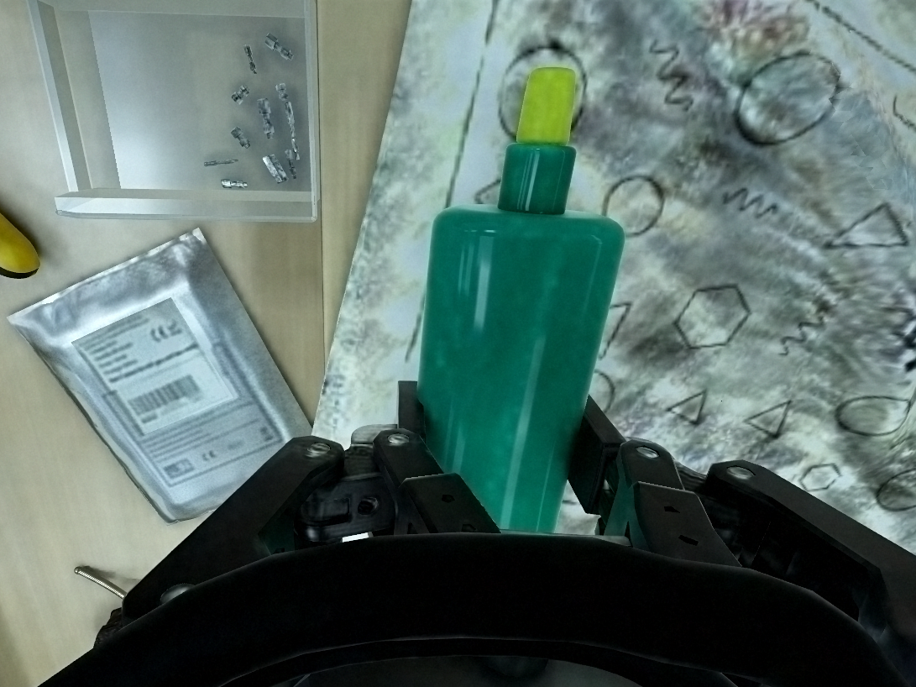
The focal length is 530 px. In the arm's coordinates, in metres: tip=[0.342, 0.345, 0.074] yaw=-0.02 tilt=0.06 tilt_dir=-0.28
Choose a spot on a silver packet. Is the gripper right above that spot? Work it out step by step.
Silver packet: at (181, 424)
Going straight down, the gripper lands at: (463, 363)
Gap right in the image ≈ -0.164 m
Gap up in the image ≈ -0.107 m
Image right, in the arm's axes = (cos(yaw), sin(yaw)) = (cos(-0.02), sin(-0.02)) = (1.000, -0.020)
Image up, in the arm's axes = (-sin(yaw), cos(yaw)) = (0.020, 1.000)
Move = gap right * image right + gap up * image up = -0.164 * (1.000, -0.020) + (-0.107) * (0.020, 1.000) = (-0.166, -0.104) m
Goal = tip + move = (0.342, 0.345) + (-0.166, -0.104) = (0.176, 0.241) m
Length of the move = sqrt((-0.166)^2 + (-0.104)^2) = 0.196 m
Lined up (within 0.02 m)? 0.196 >= 0.02, so no
